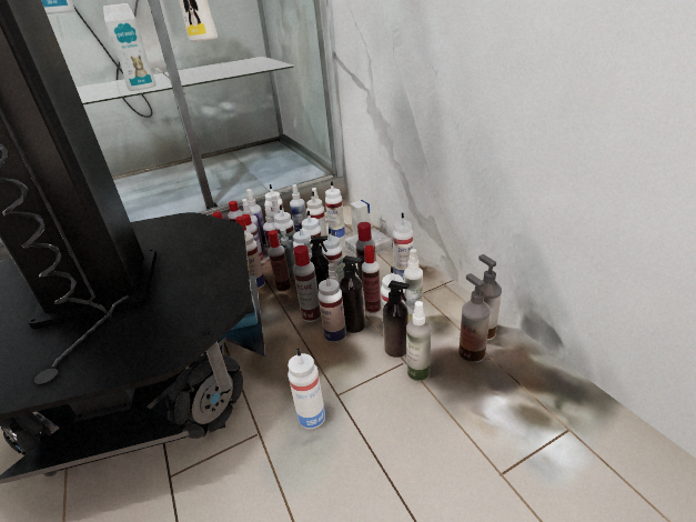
Compute the depth of the yellow label bottle located at 199,12 in camera coordinates.
(A) 436 mm
(B) 943 mm
(B)
What depth does the camera see the dark trigger bottle located at 395,339 at?
(A) 432 mm
(B) 893 mm
(B)
Hey, which is nearer the camera, the pump bottle located at 475,347 or the surface at 432,177?
(A) the surface at 432,177
(B) the pump bottle located at 475,347
(B)
i need the depth for the surface at 357,378
(A) 476 mm
(B) 886 mm
(B)
which is deeper the teal label bottle located at 134,64 or the white spray bottle located at 422,368
(A) the white spray bottle
(B) the teal label bottle
(B)
